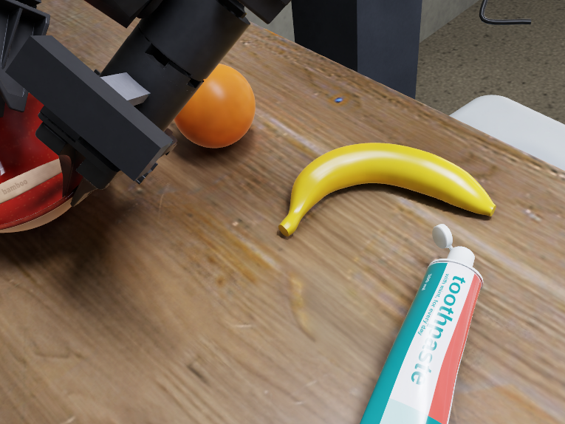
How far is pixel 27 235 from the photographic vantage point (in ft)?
1.78

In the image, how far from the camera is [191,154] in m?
0.60

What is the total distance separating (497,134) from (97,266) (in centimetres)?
101.7

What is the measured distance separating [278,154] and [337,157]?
78 mm

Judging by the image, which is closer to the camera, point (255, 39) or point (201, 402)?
point (201, 402)

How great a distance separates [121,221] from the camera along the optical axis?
1.788ft

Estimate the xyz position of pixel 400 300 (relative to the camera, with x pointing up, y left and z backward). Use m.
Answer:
(-0.064, -0.086, -0.464)

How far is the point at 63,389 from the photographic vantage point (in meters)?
0.44

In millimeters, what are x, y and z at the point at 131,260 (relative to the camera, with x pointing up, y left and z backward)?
(-39, 122, -514)

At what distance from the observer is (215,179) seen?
56.9cm

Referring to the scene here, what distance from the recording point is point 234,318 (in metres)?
0.47

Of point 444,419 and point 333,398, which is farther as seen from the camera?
point 333,398

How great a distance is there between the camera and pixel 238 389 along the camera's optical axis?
1.401 ft

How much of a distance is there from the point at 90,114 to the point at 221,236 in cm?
20.0

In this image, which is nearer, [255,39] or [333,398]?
[333,398]

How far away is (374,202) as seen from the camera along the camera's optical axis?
0.53 m

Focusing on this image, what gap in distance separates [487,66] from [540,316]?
178.2 cm
